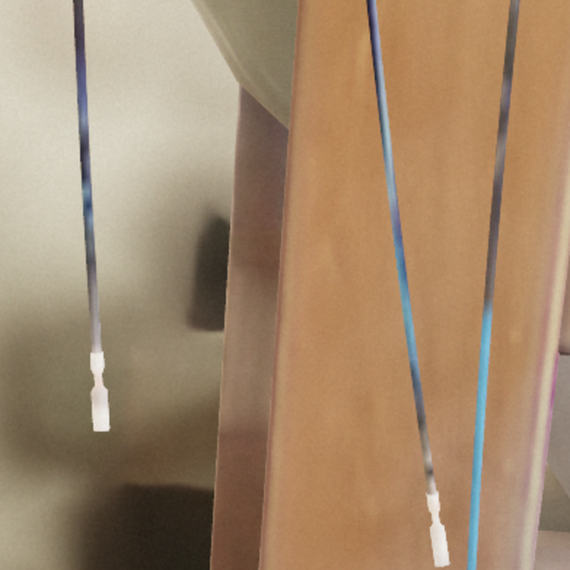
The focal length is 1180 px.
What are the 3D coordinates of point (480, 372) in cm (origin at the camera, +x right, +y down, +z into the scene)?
(3.4, 1.5, 20.1)

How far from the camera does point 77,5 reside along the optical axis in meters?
0.190

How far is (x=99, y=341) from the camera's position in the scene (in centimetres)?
20.2

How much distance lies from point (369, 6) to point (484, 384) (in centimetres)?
6.7

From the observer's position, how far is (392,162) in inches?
7.64

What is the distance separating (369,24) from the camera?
0.190 meters

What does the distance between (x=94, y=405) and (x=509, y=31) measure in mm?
94

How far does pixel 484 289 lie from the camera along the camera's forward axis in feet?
0.653

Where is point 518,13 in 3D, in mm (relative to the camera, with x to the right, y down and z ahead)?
(38, -44, 189)

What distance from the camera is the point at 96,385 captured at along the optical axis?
20.3 cm

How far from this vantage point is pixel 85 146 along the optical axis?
19.5 cm

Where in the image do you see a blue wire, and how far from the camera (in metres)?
(89, 242), 0.198 metres

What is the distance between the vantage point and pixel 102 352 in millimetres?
203
